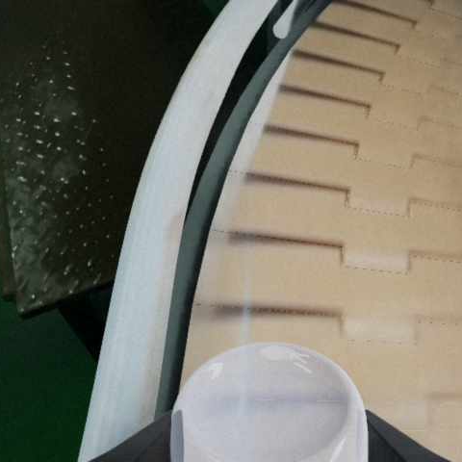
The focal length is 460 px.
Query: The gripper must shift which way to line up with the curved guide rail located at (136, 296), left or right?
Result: left
